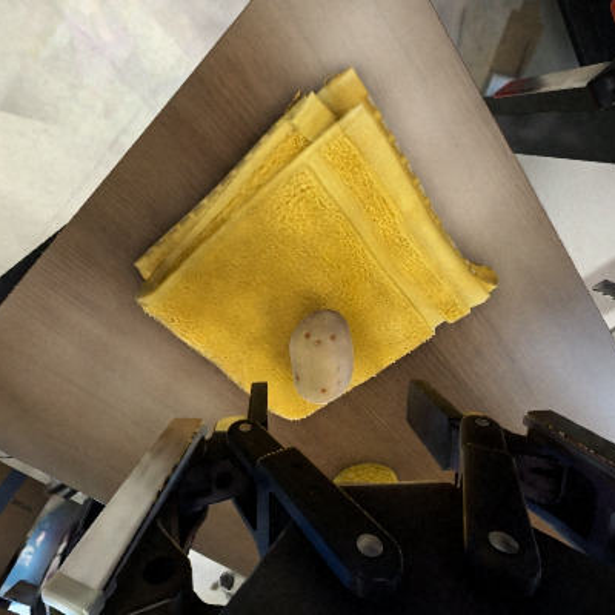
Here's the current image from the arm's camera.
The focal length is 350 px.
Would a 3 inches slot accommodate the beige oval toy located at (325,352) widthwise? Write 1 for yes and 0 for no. 1
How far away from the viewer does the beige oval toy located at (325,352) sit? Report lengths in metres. Approximately 0.198 metres.
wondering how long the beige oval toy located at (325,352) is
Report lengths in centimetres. About 5.6 centimetres.
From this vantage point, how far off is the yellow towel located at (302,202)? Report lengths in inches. 7.8 inches or so.
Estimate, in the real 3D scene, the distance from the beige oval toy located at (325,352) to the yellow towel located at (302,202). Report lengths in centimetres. About 8.6 centimetres.
